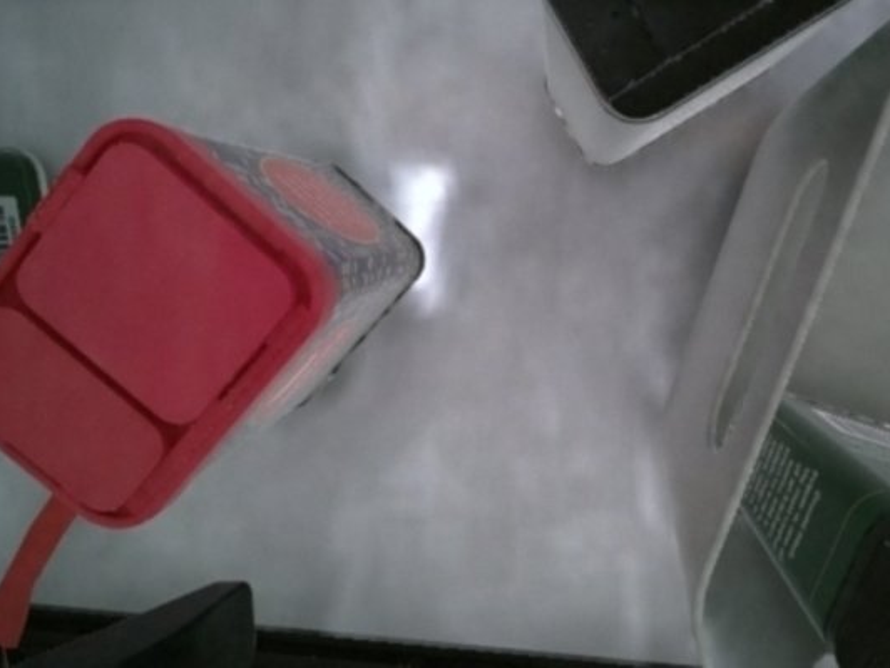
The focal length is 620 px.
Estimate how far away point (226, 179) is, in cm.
10.1
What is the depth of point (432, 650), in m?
0.20
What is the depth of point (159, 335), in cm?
10.4
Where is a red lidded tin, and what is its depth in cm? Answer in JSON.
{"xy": [191, 293], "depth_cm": 10.2}
